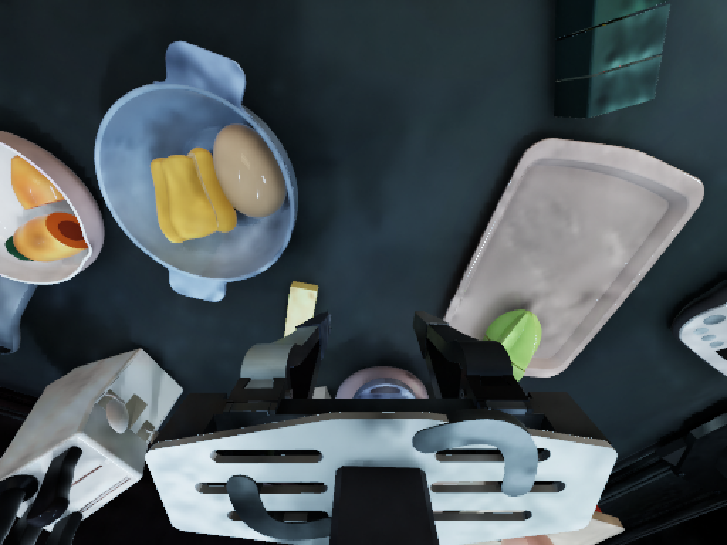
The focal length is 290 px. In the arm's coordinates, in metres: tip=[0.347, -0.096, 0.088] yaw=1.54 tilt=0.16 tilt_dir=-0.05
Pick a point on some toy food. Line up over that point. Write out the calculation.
Toy food: pixel (192, 175)
Going straight down, the gripper lands at: (370, 265)
Gap right in the image ≈ -0.117 m
Gap up in the image ≈ 0.084 m
Image right, in the arm's axes = (cos(yaw), sin(yaw)) = (cos(1.54), sin(1.54)) = (0.031, 1.000)
Image up, in the arm's axes = (-sin(yaw), cos(yaw)) = (-1.000, 0.031)
Move = gap right × image right + gap up × image up = -0.117 × (0.031, 1.000) + 0.084 × (-1.000, 0.031) = (-0.088, -0.114) m
Goal = tip + move = (0.347, -0.096) + (-0.088, -0.114) = (0.259, -0.210) m
Distance to move = √((-0.088)² + (-0.114)²) = 0.144 m
Lined up before the move (within 0.02 m)? 0.144 ≥ 0.02, so no
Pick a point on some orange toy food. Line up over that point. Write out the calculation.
Orange toy food: pixel (46, 234)
Going straight down, the gripper lands at: (370, 265)
Gap right in the image ≈ -0.234 m
Gap up in the image ≈ 0.043 m
Image right, in the arm's axes = (cos(yaw), sin(yaw)) = (cos(1.54), sin(1.54)) = (0.031, 1.000)
Image up, in the arm's axes = (-sin(yaw), cos(yaw)) = (-1.000, 0.031)
Move = gap right × image right + gap up × image up = -0.234 × (0.031, 1.000) + 0.043 × (-1.000, 0.031) = (-0.050, -0.233) m
Goal = tip + move = (0.347, -0.096) + (-0.050, -0.233) = (0.297, -0.329) m
Distance to move = √((-0.050)² + (-0.233)²) = 0.238 m
Lined up before the move (within 0.02 m)? 0.238 ≥ 0.02, so no
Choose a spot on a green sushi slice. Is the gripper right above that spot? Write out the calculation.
Green sushi slice: pixel (580, 61)
Going straight down, the gripper lands at: (370, 265)
Gap right in the image ≈ 0.118 m
Gap up in the image ≈ 0.147 m
Image right, in the arm's axes = (cos(yaw), sin(yaw)) = (cos(1.54), sin(1.54)) = (0.031, 1.000)
Image up, in the arm's axes = (-sin(yaw), cos(yaw)) = (-1.000, 0.031)
Move = gap right × image right + gap up × image up = 0.118 × (0.031, 1.000) + 0.147 × (-1.000, 0.031) = (-0.143, 0.123) m
Goal = tip + move = (0.347, -0.096) + (-0.143, 0.123) = (0.204, 0.027) m
Distance to move = √((-0.143)² + 0.123²) = 0.189 m
Lined up (within 0.02 m)? 0.189 ≥ 0.02, so no
